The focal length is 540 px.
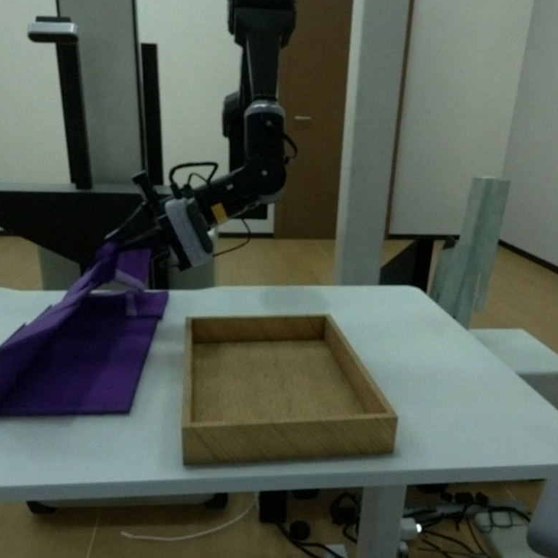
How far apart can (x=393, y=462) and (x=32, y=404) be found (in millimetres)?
398

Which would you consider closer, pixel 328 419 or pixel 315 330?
pixel 328 419

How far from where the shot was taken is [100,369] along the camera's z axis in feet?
2.235

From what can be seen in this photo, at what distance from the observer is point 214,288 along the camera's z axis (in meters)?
1.039

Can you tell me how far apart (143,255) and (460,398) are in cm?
54.1

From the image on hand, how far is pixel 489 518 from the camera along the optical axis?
1422mm

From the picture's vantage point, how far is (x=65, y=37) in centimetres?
101.2

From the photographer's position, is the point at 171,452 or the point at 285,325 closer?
the point at 171,452

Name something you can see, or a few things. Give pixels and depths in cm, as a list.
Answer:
- box (336, 400): 62.5 cm

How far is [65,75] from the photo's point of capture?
44.21 inches

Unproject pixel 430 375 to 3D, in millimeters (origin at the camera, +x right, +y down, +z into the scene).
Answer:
(201, 129, 708)

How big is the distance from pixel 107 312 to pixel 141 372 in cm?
23.4

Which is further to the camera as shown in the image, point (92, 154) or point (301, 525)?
point (301, 525)

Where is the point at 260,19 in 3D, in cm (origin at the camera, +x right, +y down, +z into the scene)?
(-2.5, -35.7, 78.8)

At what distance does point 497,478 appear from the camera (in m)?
0.524

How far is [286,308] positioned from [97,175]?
2.030 ft

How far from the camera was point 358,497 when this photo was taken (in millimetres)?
1412

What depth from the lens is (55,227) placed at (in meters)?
1.190
